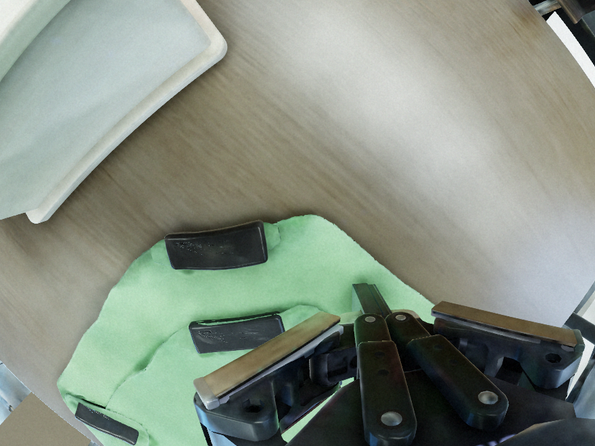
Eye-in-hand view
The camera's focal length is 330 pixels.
the surface at (387, 276) z-depth = 0.166 m
the surface at (121, 302) range from camera = 0.167 m
the surface at (470, 76) depth (from camera) = 0.146 m
depth at the surface at (27, 327) = 0.180 m
the surface at (187, 226) observed depth = 0.163 m
est. distance the surface at (121, 302) to the surface at (284, 363) = 0.119 m
camera-to-surface at (419, 190) distance = 0.159 m
